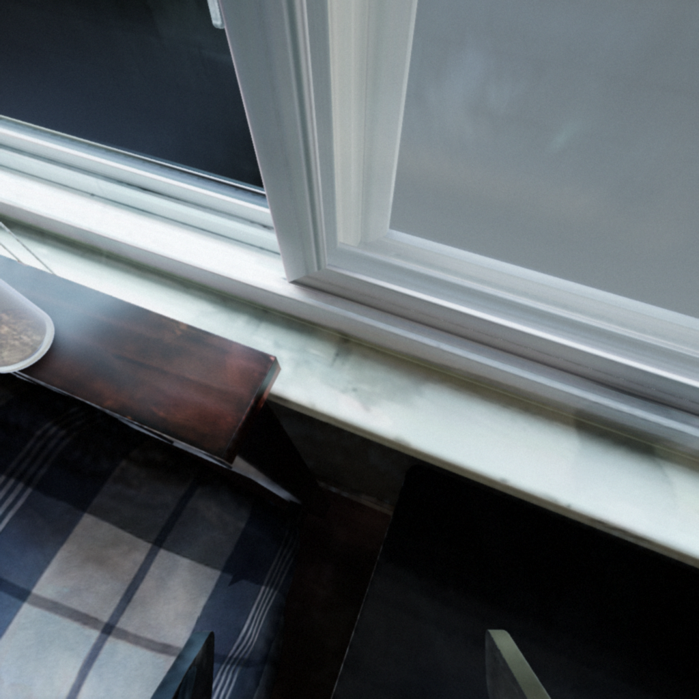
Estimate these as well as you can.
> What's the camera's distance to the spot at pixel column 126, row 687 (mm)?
Roughly 368 millimetres from the viewpoint.
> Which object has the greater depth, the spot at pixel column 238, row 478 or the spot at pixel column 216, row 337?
That's the spot at pixel column 238, row 478.
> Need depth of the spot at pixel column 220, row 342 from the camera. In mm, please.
It's about 230 millimetres away.
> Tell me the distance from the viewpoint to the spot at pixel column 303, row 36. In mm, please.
139 millimetres, roughly.
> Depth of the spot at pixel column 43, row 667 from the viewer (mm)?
Depth: 347 millimetres.
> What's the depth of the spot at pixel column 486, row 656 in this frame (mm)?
120 millimetres or so.
